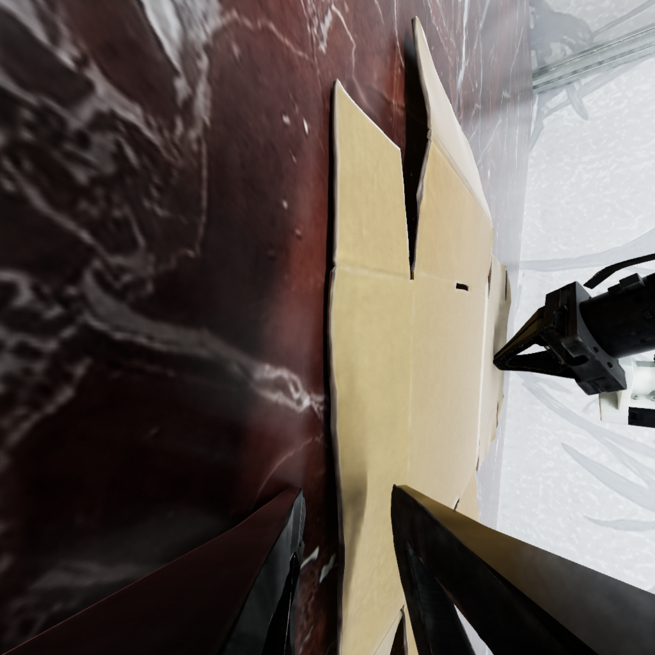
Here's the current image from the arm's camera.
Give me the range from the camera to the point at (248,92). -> 0.061 meters
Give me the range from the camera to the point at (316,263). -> 0.082 meters
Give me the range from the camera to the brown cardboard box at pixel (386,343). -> 0.105 meters
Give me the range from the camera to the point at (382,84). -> 0.105 meters
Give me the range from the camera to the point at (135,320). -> 0.047 meters
